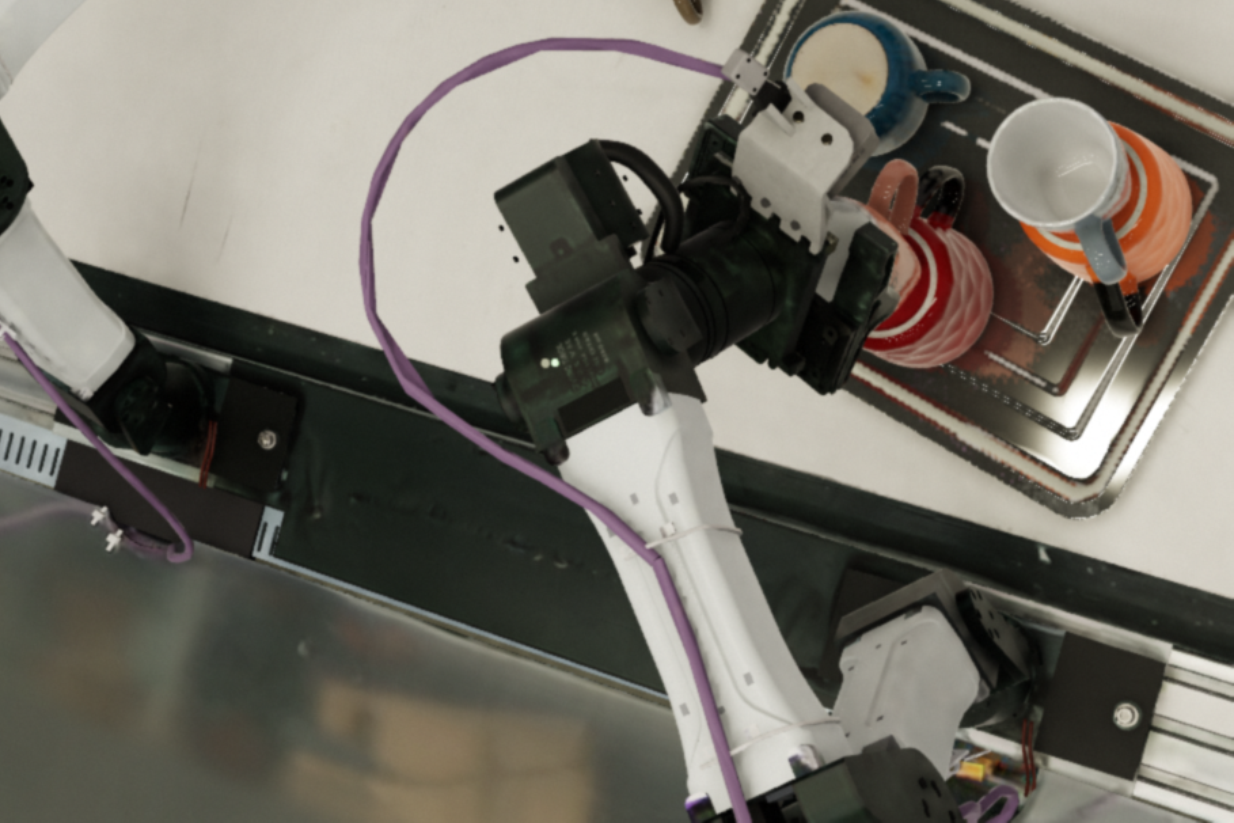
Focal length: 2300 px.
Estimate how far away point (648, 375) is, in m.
1.02
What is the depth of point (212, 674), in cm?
161.7
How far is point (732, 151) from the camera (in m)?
1.18
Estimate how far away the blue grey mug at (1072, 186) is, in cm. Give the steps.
True size ≈ 6.3 cm
Endpoints: (1041, 229), (1114, 130)
Size in the image = √((1114 − 1041)² + (229 − 130)²) = 123 px
Distance from the camera = focal length × true size / size in the image = 2300 × 6.3 / 123 = 117.8 cm
